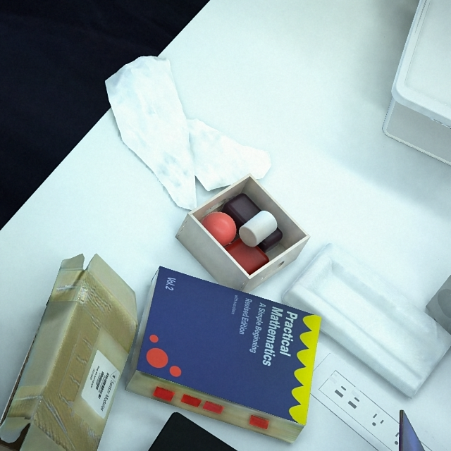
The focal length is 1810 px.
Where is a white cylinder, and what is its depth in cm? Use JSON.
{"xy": [247, 233], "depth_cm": 254.2}
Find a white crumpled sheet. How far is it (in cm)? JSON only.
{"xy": [163, 139], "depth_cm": 264.1}
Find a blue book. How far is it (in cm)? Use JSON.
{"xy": [197, 372], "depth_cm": 240.1}
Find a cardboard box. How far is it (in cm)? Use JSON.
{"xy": [105, 328], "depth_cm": 235.8}
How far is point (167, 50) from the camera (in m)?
2.765
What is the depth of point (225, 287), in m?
2.501
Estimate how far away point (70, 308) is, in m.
2.319
